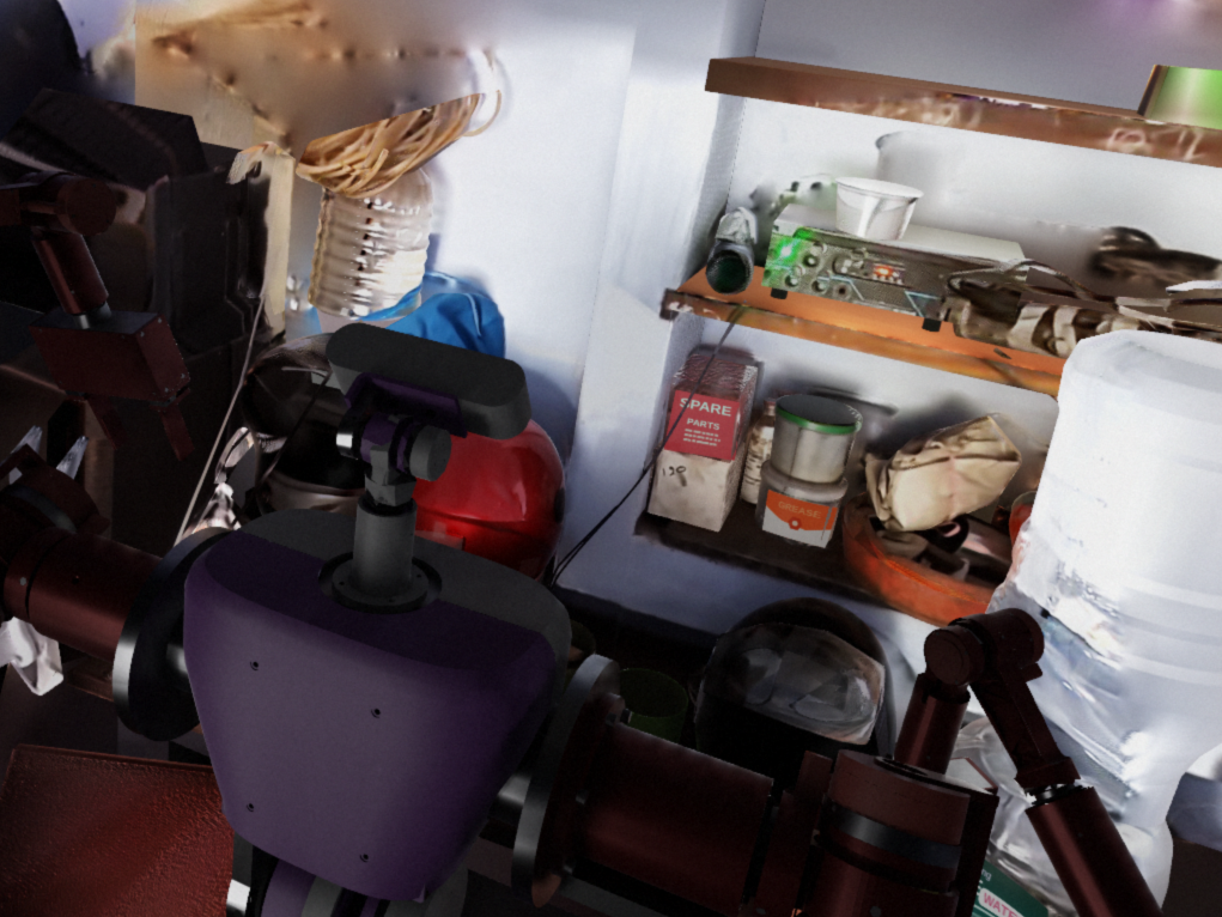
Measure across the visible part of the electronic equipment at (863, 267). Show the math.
Physical span ≈ 30.6 cm
Opposite edges: (768, 251), (1020, 295)
Span in the image = √((1020 − 768)² + (295 − 251)²) = 256 px
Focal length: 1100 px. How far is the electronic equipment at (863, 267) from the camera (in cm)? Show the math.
Depth = focal length × physical span ÷ span in the image = 1100 × 30.6 ÷ 256 = 131.5 cm
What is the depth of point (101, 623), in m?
0.883
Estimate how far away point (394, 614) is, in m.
0.774
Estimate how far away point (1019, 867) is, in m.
1.068
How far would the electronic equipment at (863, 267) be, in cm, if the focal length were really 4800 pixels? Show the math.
Depth = focal length × physical span ÷ span in the image = 4800 × 30.6 ÷ 256 = 573.8 cm
